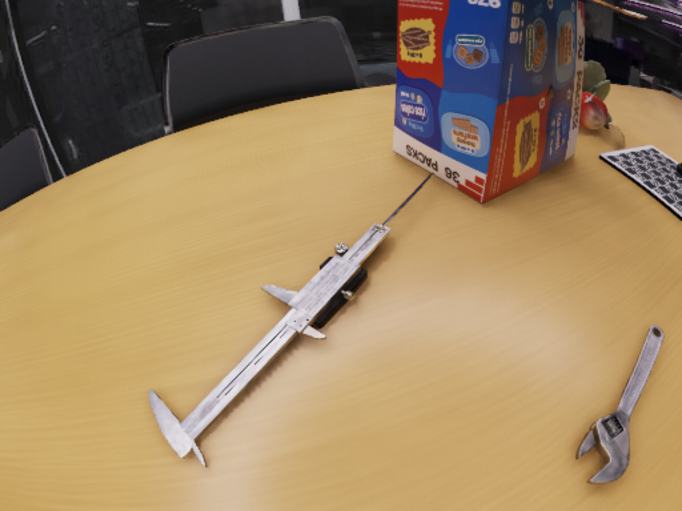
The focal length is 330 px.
[request] distance from camera to the silver caliper at 327,290? Roughly is fine. Write numbers in words.
[reply] twenty-four centimetres
[request] Is the snack box at 484,76 in front of the silver adjustable wrench at 613,429, as seen from the camera?
[reply] no
[request] Estimate the real-world distance between the silver caliper at 327,290 and the silver adjustable wrench at 613,429. Roughly is fine. Write numbers in words.
[reply] twenty-two centimetres
[request] How much more remote from the camera is the point at 200,205 than the point at 191,245? Roughly is fine. Write numbers in words.
[reply] six centimetres
[request] Report the depth value at the point at 592,186. Roughly is fine. Write numbers in words.
[reply] thirty-four centimetres
[request] Please tell me whether the point at 143,370 or the point at 173,294 is farther from the camera.
[reply] the point at 173,294
[request] depth of the point at 590,148
Roughly is fine. Write numbers in words.
[reply] forty-three centimetres
